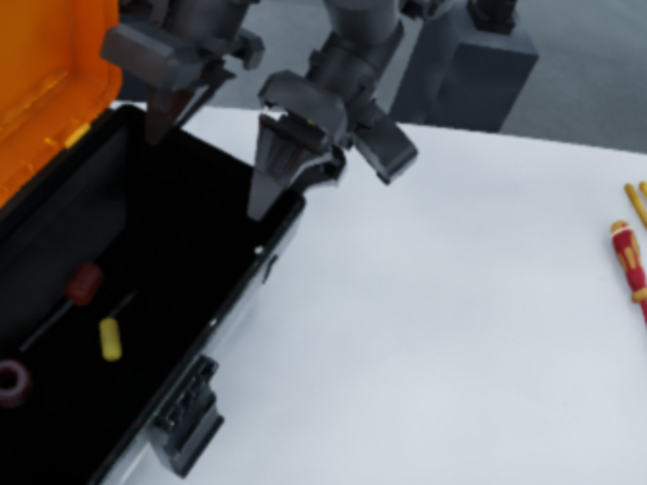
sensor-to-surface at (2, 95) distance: 45.3 cm.
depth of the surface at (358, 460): 56.8 cm.
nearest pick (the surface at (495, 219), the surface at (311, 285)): The surface at (311, 285).
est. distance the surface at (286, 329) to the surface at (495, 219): 29.2 cm.
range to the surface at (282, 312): 63.5 cm.
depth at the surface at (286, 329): 62.5 cm.
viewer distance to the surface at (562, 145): 88.0 cm.
